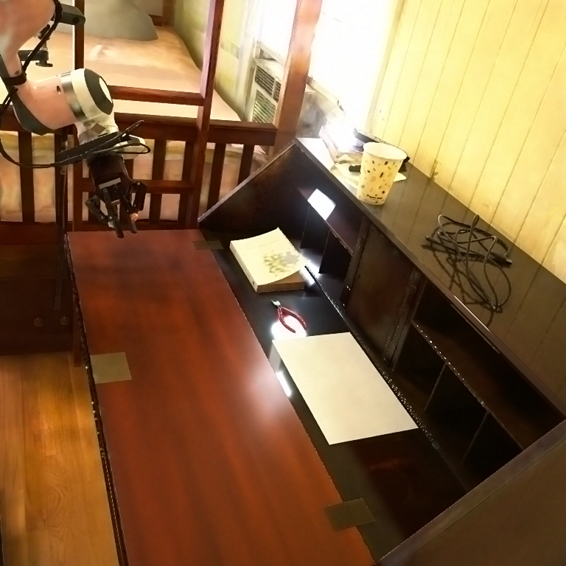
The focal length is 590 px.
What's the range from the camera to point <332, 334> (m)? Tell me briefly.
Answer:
Looks like 1.26 meters.
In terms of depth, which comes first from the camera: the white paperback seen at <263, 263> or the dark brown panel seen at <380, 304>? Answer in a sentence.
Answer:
I'd say the dark brown panel.
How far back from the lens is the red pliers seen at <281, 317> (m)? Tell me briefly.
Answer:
About 1.27 meters.
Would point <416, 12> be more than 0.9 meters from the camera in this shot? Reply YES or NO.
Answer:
YES
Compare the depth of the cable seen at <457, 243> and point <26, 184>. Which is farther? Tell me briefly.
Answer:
Point <26, 184>, by depth.
